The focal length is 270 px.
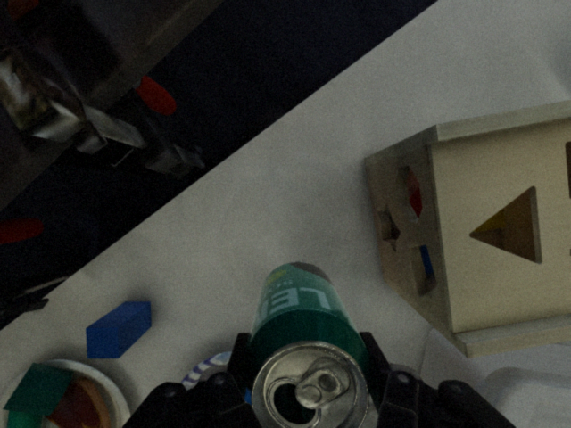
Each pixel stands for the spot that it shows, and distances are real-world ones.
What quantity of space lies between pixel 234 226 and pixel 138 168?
0.786 ft

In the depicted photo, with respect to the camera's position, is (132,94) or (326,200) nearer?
(132,94)

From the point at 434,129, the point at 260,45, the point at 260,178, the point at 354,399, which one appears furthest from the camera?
the point at 260,45

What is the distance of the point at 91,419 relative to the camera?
0.294 metres

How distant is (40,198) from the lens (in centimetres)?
104.8

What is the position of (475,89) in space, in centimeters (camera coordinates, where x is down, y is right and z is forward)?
(-13.1, 20.1, 28.3)

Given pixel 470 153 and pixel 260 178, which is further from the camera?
pixel 260 178

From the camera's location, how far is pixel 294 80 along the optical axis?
1.008 metres

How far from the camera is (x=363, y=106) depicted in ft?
0.936

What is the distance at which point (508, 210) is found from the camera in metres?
0.272

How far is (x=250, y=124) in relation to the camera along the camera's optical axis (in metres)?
1.021

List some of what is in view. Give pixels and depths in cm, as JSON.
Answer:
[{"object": "blue block", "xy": [125, 322], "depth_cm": 25.6}, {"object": "green block", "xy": [33, 390], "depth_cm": 26.4}]

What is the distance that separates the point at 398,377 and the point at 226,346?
24.0 centimetres

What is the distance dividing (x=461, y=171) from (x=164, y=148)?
19.5cm

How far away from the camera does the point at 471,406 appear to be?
9.8cm

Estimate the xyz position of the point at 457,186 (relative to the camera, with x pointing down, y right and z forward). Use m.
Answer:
(-0.017, 0.104, 0.164)

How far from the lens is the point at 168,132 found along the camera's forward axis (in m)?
1.025

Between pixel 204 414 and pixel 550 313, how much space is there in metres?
0.210
